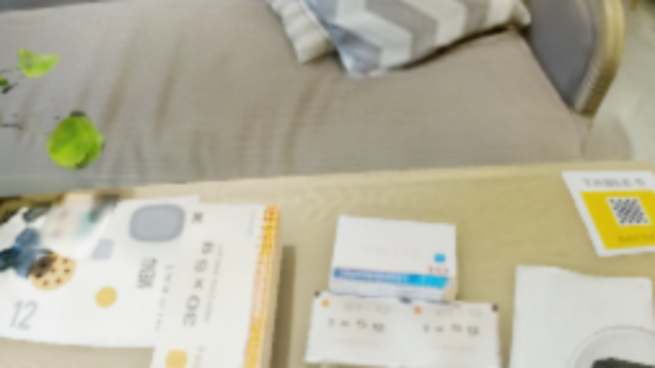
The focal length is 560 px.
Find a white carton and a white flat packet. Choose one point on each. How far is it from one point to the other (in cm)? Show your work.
White carton: pixel (226, 257), depth ≈ 42.3 cm
White flat packet: pixel (394, 340), depth ≈ 42.1 cm
Gap in the image plane ≈ 14.3 cm
Depth gap = 42.3 - 42.1 = 0.2 cm
Total distance = √(gap in the image plane² + depth gap²) = √(14.3² + 0.2²) = 14.3 cm
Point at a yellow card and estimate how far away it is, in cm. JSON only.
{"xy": [625, 195], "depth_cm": 52.6}
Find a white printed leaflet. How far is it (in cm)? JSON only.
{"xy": [63, 314], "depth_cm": 44.5}
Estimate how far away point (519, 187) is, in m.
0.541
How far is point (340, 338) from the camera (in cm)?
42.2
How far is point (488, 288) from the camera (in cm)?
45.9
